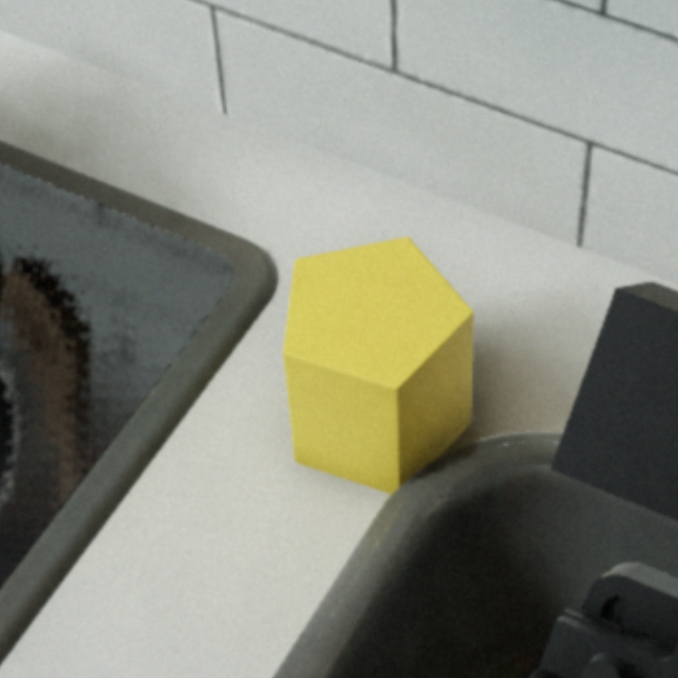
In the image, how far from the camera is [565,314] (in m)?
0.418

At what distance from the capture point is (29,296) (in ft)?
1.391

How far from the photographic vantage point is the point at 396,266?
377 millimetres

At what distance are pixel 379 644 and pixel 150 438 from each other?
0.069 meters

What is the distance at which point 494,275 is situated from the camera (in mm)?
426

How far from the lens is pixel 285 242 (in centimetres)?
43.6

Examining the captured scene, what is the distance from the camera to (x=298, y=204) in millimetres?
443

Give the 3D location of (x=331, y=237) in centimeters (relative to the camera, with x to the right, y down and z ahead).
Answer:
(-0.2, -2.5, 43.6)

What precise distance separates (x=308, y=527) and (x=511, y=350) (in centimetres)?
6.5

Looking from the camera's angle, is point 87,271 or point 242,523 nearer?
point 242,523

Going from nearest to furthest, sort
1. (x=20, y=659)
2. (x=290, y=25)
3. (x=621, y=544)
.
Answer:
1. (x=20, y=659)
2. (x=621, y=544)
3. (x=290, y=25)

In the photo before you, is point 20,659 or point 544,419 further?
point 544,419

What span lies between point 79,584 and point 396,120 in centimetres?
13.5

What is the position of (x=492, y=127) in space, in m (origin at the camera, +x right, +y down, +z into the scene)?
(0.035, -0.049, 0.415)

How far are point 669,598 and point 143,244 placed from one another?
19.4 centimetres

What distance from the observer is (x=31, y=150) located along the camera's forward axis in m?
0.458

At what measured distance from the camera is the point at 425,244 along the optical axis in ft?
1.421

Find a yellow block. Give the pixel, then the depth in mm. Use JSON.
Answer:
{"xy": [398, 381], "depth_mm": 358}
